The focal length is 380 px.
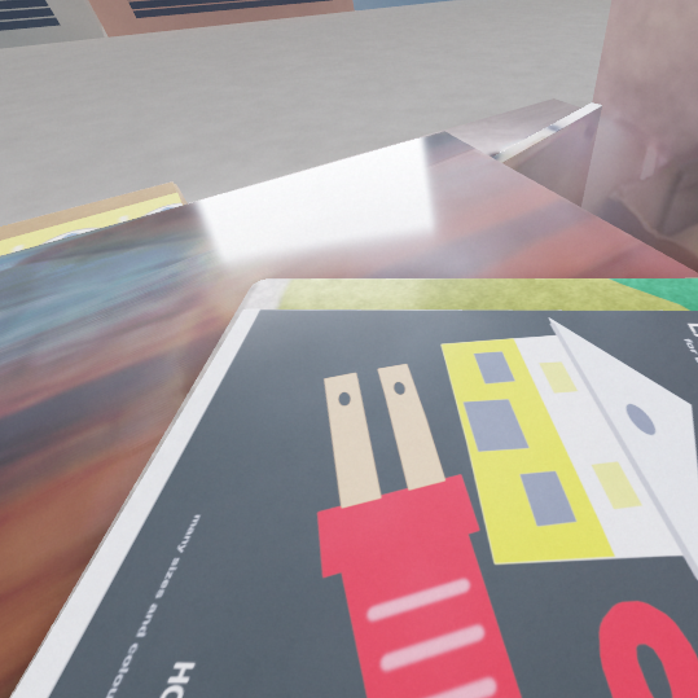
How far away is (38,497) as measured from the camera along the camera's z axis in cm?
16.7

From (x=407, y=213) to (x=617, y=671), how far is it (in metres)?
0.21

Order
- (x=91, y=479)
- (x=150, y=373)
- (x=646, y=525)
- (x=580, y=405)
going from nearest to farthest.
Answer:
1. (x=646, y=525)
2. (x=580, y=405)
3. (x=91, y=479)
4. (x=150, y=373)

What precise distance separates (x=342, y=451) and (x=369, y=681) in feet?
0.16

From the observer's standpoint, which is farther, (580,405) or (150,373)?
(150,373)

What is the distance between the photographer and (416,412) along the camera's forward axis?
0.12 meters

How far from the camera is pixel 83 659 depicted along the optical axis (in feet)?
0.38

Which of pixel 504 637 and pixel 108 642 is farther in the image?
pixel 108 642

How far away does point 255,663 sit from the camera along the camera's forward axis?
0.10 meters

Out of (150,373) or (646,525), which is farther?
(150,373)

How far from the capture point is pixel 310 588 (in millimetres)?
107

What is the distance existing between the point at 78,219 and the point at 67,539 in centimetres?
57.7

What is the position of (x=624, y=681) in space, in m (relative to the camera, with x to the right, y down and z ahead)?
(0.058, 0.064, 0.075)

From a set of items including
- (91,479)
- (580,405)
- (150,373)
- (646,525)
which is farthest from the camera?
(150,373)

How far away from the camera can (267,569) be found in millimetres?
113

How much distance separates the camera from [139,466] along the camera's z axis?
0.536 feet

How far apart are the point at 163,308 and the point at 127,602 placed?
0.416 feet

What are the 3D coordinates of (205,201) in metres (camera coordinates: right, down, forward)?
(-0.078, -0.104, 0.279)

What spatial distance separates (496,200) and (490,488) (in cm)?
18.0

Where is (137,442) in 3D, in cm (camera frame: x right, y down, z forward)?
(-5.9, 2.5, 17.0)

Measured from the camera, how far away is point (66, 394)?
0.19m

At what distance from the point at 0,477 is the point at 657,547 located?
197 mm

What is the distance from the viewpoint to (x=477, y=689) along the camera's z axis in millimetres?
85
